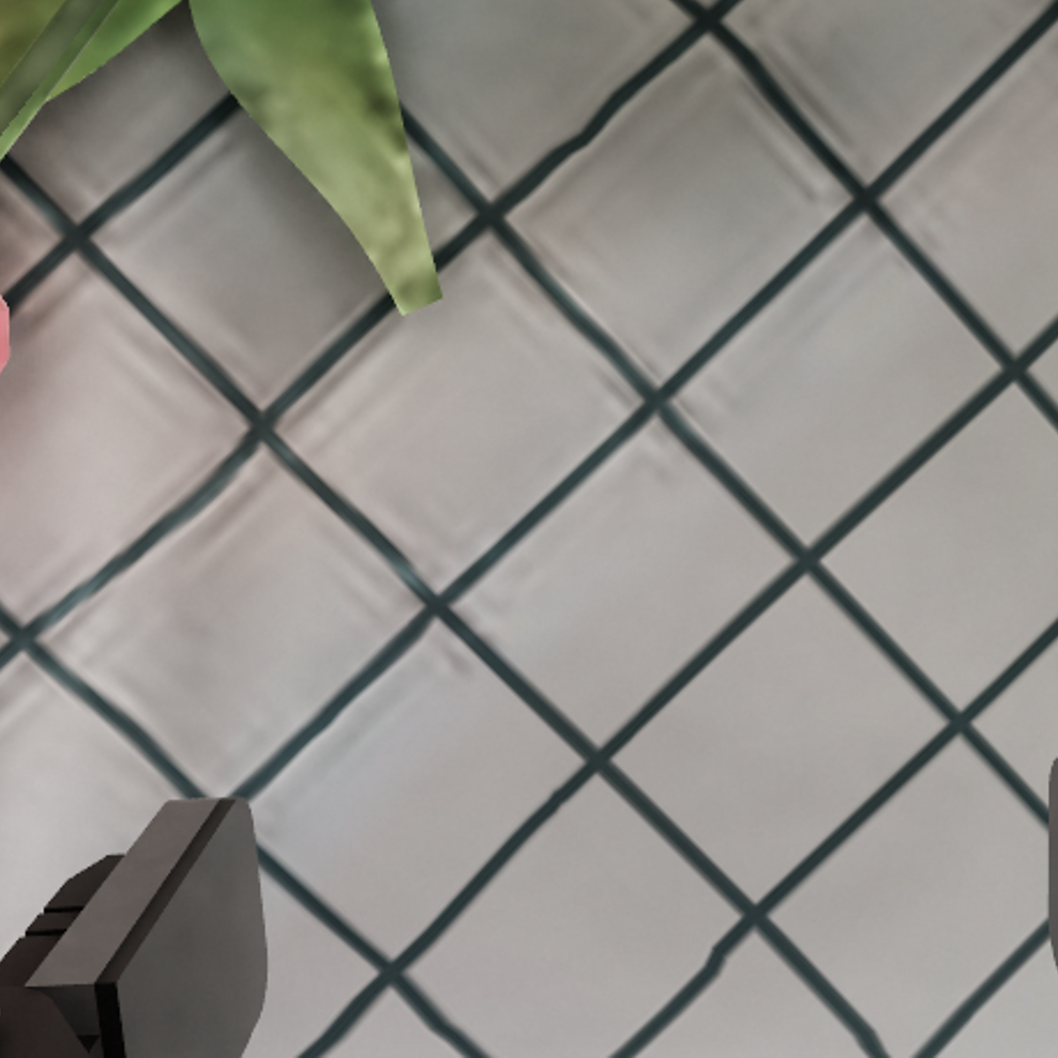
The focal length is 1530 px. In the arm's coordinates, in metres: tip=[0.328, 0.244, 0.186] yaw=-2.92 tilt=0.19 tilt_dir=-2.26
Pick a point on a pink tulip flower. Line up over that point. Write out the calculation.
Pink tulip flower: at (300, 93)
Going straight down, the gripper lands at: (563, 668)
Gap right in the image: about -0.035 m
Gap up in the image: about 0.091 m
Image right, in the arm's axes = (cos(yaw), sin(yaw)) = (cos(-2.92), sin(-2.92)) = (-0.976, -0.220)
Image up, in the arm's axes = (-sin(yaw), cos(yaw)) = (0.220, -0.976)
Move = gap right * image right + gap up * image up = -0.035 * (-0.976, -0.220) + 0.091 * (0.220, -0.976) = (0.054, -0.081) m
New position = tip + move = (0.328, 0.244) + (0.054, -0.081) = (0.382, 0.163) m
Distance to move = sqrt(0.054^2 + (-0.081)^2) = 0.097 m
Lined up before the move (within 0.02 m)? 0.097 >= 0.02, so no
